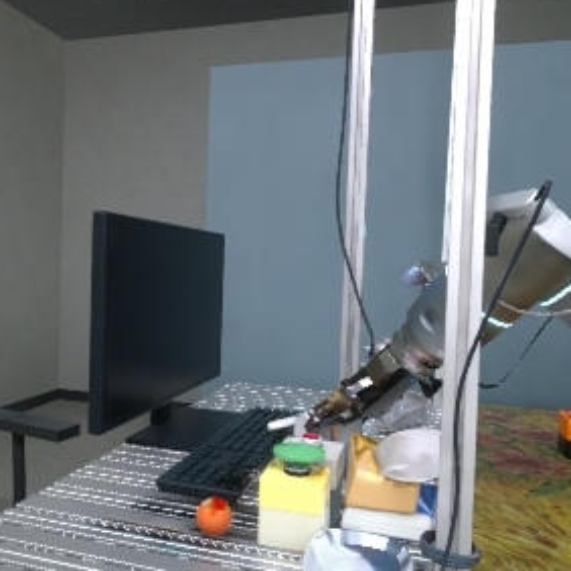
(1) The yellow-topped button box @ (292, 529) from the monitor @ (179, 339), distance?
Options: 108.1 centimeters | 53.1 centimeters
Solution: 53.1 centimeters
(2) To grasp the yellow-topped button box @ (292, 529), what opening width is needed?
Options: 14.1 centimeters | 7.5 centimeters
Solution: 7.5 centimeters
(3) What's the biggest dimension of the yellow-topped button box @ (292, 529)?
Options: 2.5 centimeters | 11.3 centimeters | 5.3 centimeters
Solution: 11.3 centimeters
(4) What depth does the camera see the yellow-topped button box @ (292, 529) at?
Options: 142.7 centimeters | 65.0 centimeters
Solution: 65.0 centimeters
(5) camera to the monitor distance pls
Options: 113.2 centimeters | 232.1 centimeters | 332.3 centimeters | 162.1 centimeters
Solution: 113.2 centimeters
